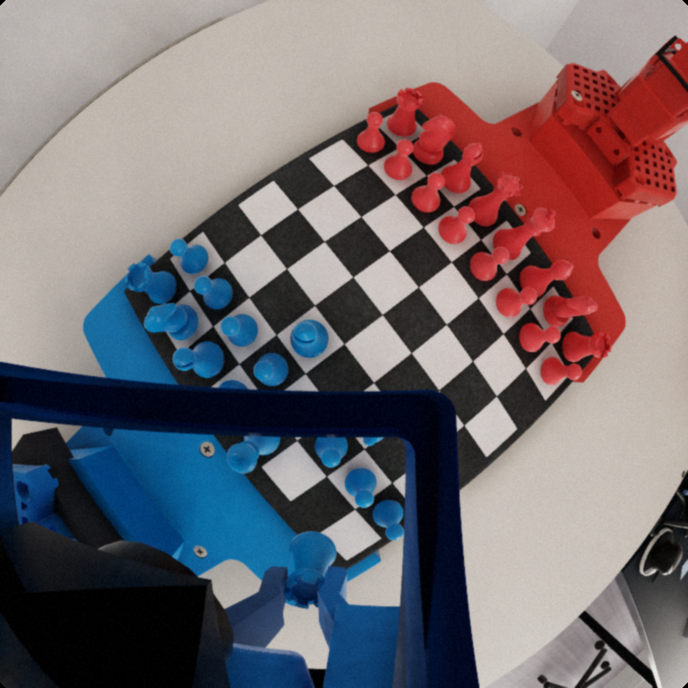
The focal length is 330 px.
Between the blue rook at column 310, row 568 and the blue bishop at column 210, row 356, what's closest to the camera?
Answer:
The blue rook
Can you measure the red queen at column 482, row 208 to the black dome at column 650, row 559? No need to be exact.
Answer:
34 cm
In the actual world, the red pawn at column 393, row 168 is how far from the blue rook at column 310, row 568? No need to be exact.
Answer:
17 cm
